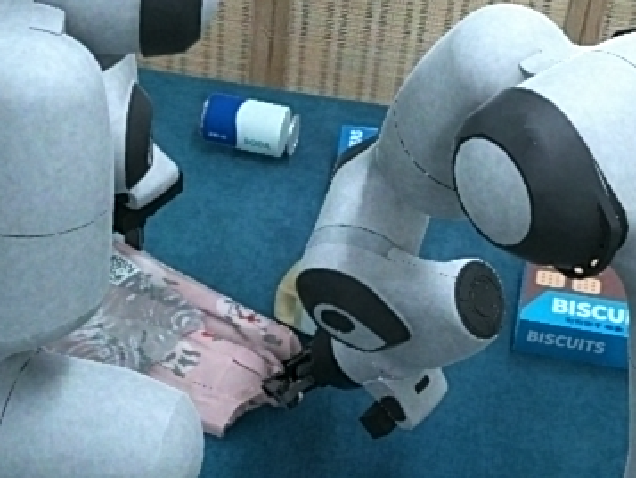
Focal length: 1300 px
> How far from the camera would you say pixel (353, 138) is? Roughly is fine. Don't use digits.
One hundred sixty-six centimetres
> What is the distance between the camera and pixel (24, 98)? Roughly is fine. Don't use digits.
Seventy-six centimetres
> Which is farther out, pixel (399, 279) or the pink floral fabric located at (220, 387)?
The pink floral fabric located at (220, 387)
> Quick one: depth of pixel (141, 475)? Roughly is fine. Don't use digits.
Eighty-nine centimetres
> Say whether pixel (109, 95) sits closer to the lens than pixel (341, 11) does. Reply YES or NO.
YES
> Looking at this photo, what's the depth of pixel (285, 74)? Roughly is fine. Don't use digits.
Two hundred twenty-two centimetres
